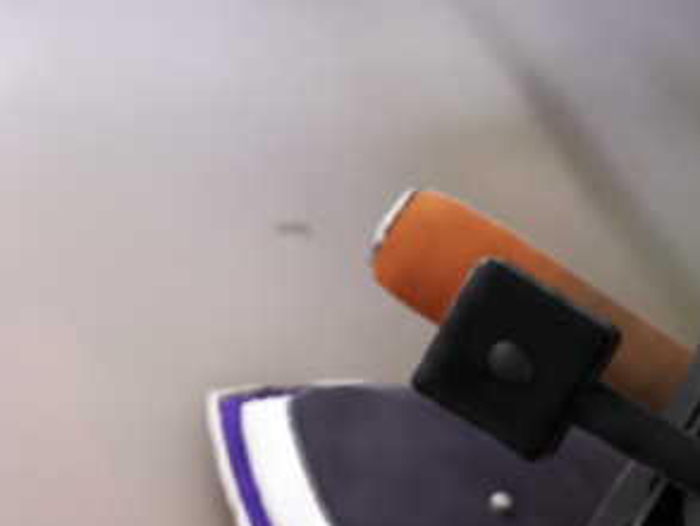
(1) Compared to pixel x=533, y=407, how much farther from the lens is pixel x=598, y=453? (Unit: centimeters) Number only.
Solution: 17.6
(2) Which of pixel x=686, y=486 and pixel x=447, y=465 is at the front, depth-wise?
Solution: pixel x=686, y=486
(3) Quick sanity check: pixel x=522, y=307 more than 40 cm out from the camera? Write 1 for yes and 0 for no.
Solution: 1
(4) Estimate the distance from the camera to pixel x=419, y=304. (Unit: centimeters) Number only.
Solution: 85.8
